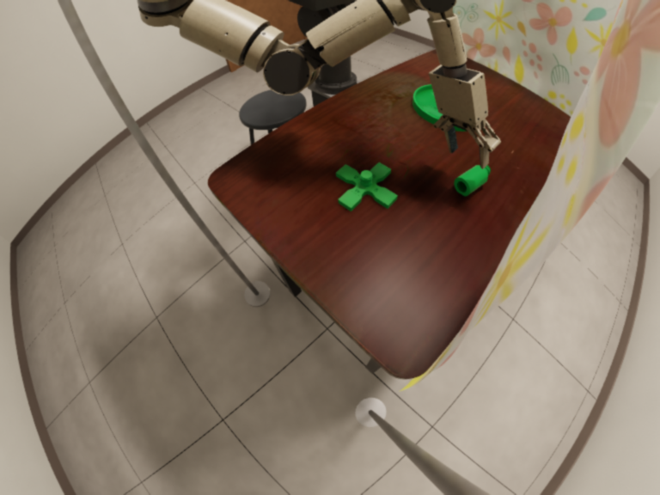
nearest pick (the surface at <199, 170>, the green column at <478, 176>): green column at <478, 176>
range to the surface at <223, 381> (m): 1.08
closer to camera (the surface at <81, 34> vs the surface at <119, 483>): surface at <81, 34>
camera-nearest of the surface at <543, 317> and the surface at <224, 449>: surface at <224, 449>
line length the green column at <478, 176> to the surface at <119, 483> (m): 1.88
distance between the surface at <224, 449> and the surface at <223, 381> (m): 0.30
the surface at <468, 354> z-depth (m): 1.07
